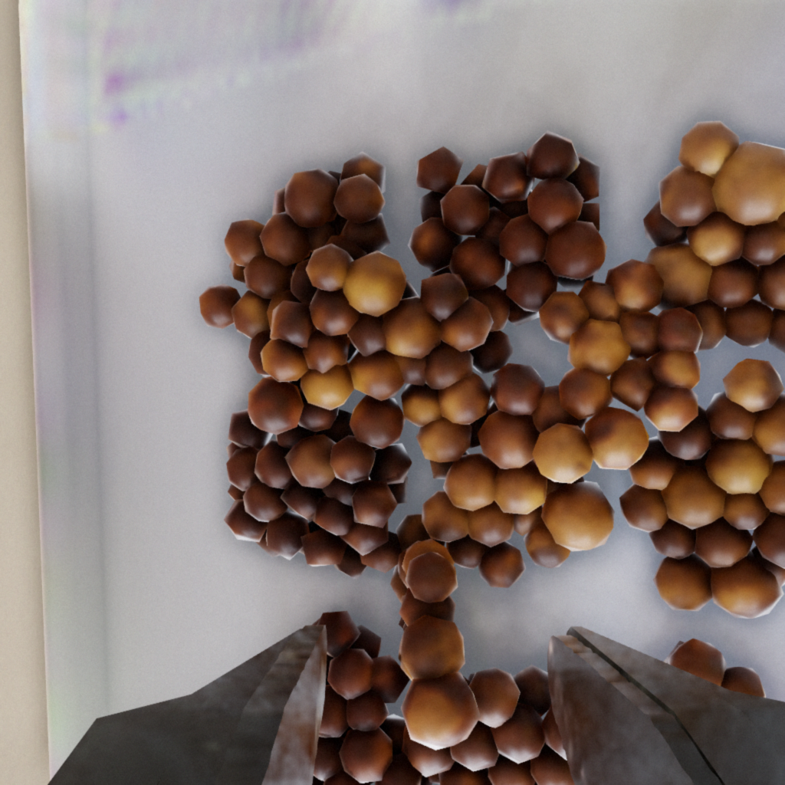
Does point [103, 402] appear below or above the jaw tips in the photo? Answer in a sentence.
In the photo, point [103, 402] is above the jaw tips.
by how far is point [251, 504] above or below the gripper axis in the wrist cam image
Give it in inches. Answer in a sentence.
Point [251, 504] is 0.4 inches up.
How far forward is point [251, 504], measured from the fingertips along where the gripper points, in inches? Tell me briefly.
Roughly 0.9 inches.
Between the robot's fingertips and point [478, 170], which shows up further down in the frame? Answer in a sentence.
In the frame, the robot's fingertips appear further down.
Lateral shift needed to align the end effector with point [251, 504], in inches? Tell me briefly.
Probably 0.9 inches to the left.
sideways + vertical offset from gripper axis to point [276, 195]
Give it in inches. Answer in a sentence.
The move is 0.8 inches to the left and 2.1 inches up.
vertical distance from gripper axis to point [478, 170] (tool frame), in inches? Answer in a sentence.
Point [478, 170] is 2.2 inches up.
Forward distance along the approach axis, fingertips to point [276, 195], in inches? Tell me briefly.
Still 1.1 inches.
